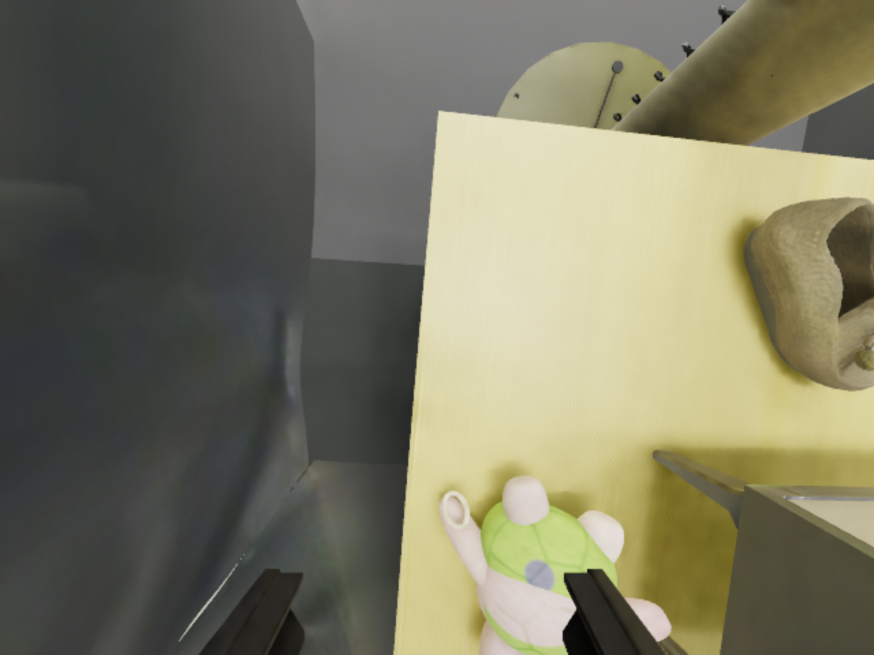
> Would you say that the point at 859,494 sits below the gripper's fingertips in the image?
No
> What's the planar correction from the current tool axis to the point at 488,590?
6.1 centimetres right; 23.2 centimetres down
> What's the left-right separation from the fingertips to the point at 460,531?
3.1 centimetres right
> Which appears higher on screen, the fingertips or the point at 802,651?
The fingertips
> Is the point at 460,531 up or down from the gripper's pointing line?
Down
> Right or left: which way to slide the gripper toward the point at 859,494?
Right
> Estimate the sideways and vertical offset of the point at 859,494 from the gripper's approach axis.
39.1 centimetres right; 7.7 centimetres down
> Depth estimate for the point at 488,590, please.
Approximately 32.8 centimetres
